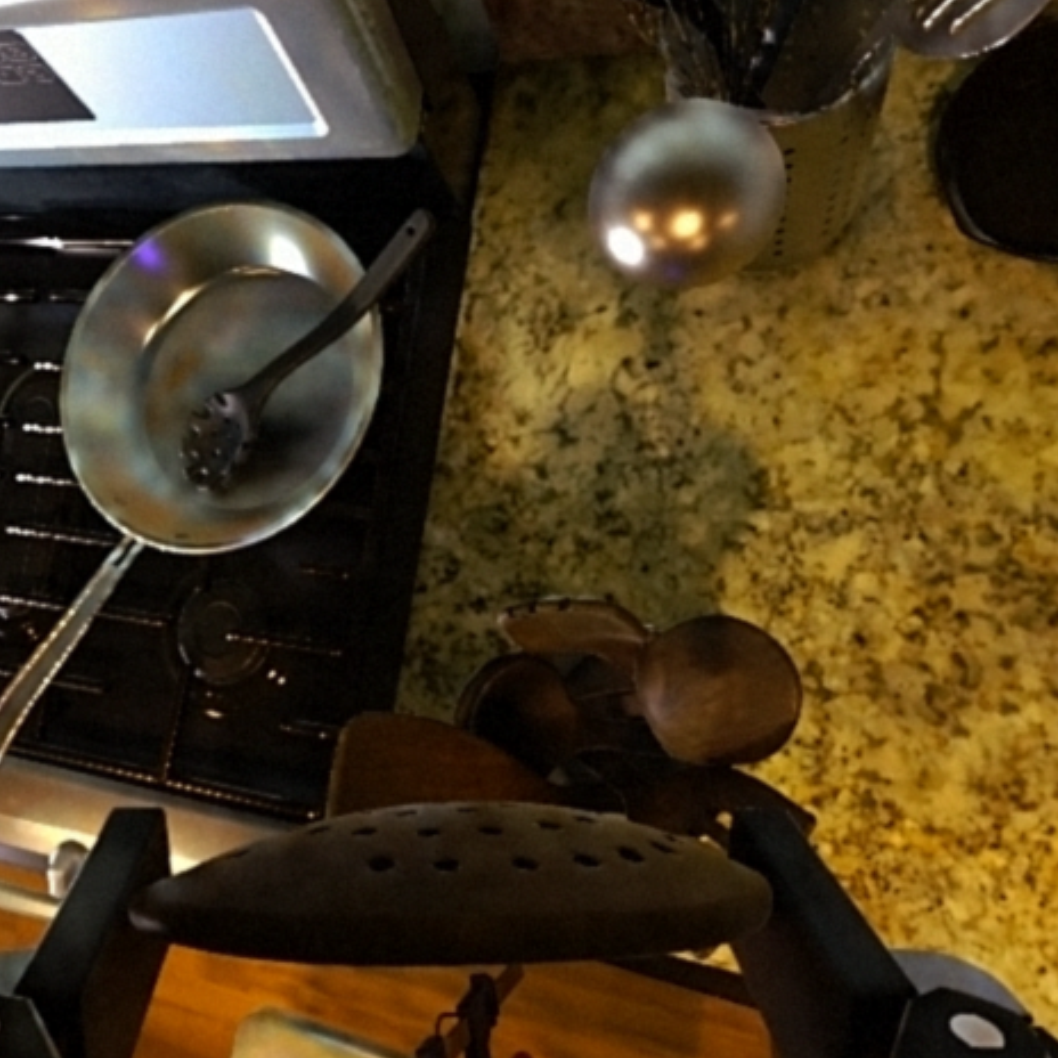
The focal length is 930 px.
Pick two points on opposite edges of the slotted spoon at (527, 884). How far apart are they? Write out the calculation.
Actual span ≈ 7.0 cm
Edges: (152, 884), (767, 884)
Span in pixels = 767 - 152 = 615 px
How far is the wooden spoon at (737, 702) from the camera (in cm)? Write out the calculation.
Actual span ≈ 8.2 cm
Edges: (636, 652), (793, 730)
Span in pixels = √((793 - 636)² + (730 - 652)²) = 175 px
Depth = focal length × actual span / span in pixels = 930 × 8.2 / 175 = 43.6 cm
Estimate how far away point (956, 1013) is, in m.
0.089
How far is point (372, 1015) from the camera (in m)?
1.588
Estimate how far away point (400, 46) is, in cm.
55.7
